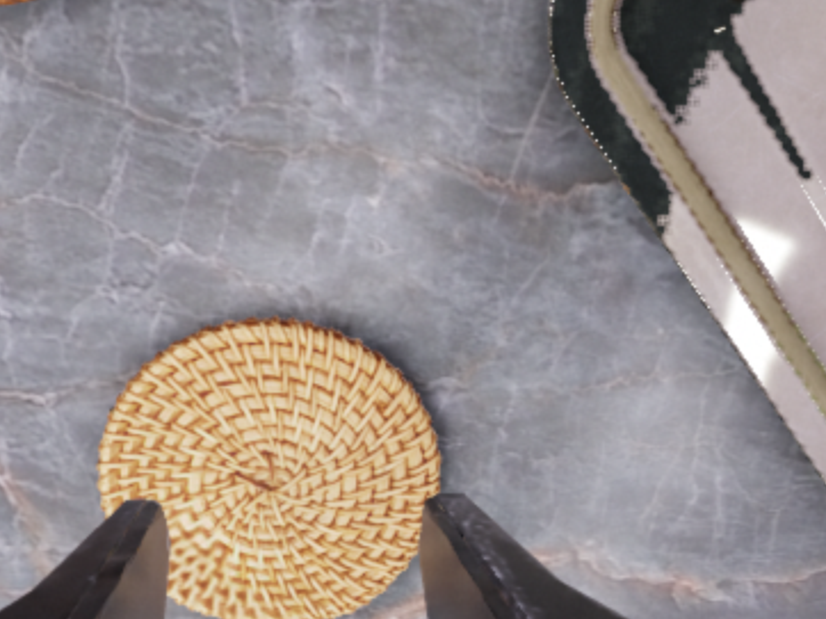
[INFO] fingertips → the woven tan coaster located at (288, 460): 6.5 inches
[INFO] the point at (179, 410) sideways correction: 1.3 inches to the left
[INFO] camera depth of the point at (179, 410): 11.7 inches
